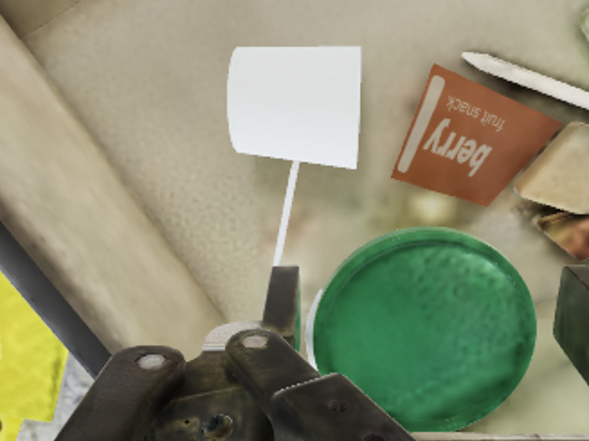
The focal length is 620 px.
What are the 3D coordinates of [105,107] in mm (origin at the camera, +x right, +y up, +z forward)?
(-85, 51, 283)

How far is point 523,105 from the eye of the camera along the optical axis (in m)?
0.275

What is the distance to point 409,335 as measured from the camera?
240 mm

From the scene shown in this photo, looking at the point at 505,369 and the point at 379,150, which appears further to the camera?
the point at 379,150

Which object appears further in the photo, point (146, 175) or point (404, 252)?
point (146, 175)

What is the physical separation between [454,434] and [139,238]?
0.201 m

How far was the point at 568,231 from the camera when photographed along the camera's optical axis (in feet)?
0.934

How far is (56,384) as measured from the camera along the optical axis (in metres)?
0.323

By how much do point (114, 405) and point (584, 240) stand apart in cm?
25.1

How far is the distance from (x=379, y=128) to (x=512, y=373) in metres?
0.121

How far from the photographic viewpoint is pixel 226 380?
0.375 feet

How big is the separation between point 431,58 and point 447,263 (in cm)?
9.8

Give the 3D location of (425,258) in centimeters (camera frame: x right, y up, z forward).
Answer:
(5.0, -1.4, 23.0)

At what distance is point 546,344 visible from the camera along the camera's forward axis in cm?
27.8

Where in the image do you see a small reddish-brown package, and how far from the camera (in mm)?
(444, 146), 279 mm

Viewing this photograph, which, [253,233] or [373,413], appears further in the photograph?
[253,233]

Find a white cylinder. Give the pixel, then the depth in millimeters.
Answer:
(314, 87), 235 millimeters

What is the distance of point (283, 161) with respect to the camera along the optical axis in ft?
0.946

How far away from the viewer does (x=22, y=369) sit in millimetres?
321
